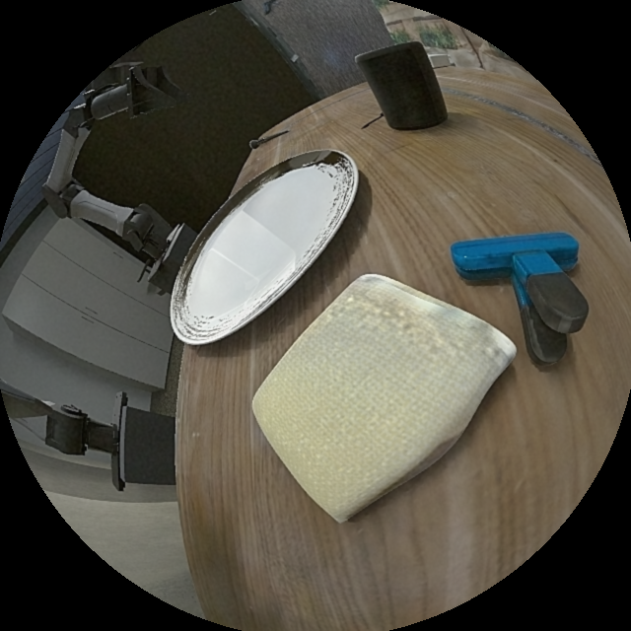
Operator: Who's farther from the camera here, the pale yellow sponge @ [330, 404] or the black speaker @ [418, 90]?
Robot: the black speaker
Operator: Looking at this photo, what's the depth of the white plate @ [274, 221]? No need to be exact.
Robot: ~0.21 m
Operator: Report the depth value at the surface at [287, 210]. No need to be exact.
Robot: ~0.21 m
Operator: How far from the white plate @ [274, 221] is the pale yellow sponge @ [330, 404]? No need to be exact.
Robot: ~0.19 m
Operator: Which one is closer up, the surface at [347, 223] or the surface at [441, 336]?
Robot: the surface at [441, 336]
